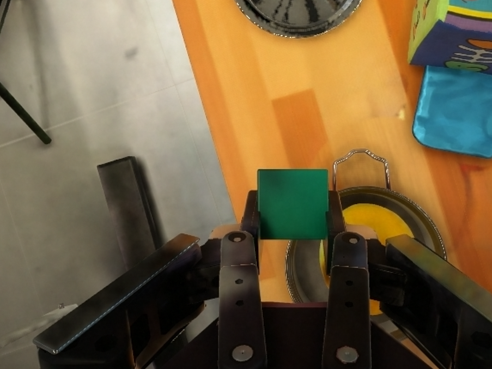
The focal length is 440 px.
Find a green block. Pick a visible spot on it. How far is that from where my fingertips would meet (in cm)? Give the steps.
Where the fingertips would meet: at (292, 211), depth: about 20.7 cm
Green block: at (303, 210), depth: about 18.2 cm
Forward = object depth - fingertip depth = 18.2 - 20.7 = -2.5 cm
Right of the fingertips: about 0.4 cm
Down from the fingertips: about -0.3 cm
Distance = sqrt(forward^2 + right^2 + down^2) = sqrt((-2.5)^2 + 0.4^2 + (-0.3)^2) = 2.5 cm
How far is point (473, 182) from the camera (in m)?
0.301
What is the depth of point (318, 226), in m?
0.182
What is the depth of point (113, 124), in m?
0.894
